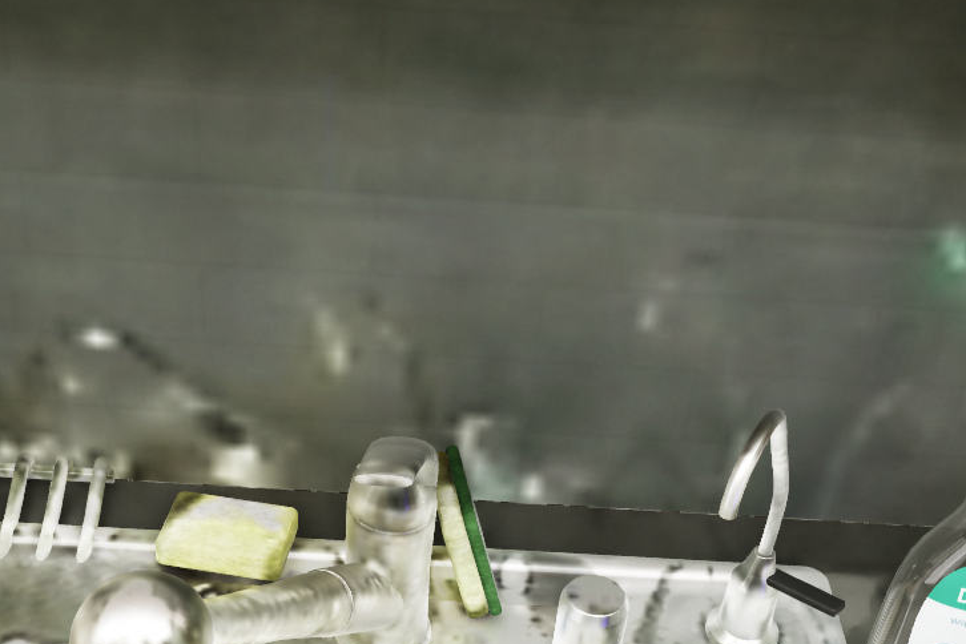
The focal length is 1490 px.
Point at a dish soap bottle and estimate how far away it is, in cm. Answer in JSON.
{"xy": [938, 636], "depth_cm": 74.0}
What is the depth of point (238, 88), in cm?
78.7
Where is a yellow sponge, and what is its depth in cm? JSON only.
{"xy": [232, 530], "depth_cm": 88.2}
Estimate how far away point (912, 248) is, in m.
0.84
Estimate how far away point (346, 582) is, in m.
0.74
